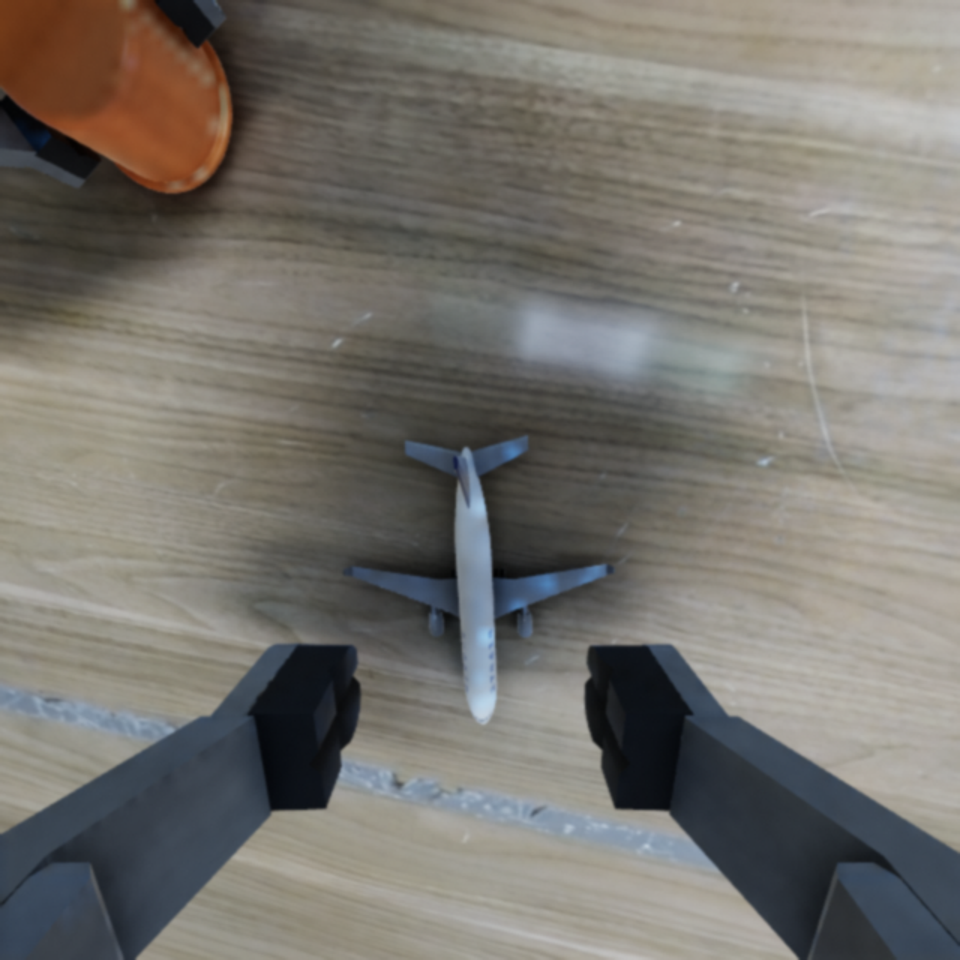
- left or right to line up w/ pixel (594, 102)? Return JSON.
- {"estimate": "right"}
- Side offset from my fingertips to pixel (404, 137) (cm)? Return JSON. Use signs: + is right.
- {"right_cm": -2.8}
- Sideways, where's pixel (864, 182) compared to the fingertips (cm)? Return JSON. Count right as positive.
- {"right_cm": 14.3}
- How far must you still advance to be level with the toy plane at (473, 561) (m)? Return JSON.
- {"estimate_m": 0.078}
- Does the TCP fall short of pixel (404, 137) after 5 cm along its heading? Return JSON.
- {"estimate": true}
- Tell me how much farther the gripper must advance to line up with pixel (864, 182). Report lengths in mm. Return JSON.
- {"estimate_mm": 94}
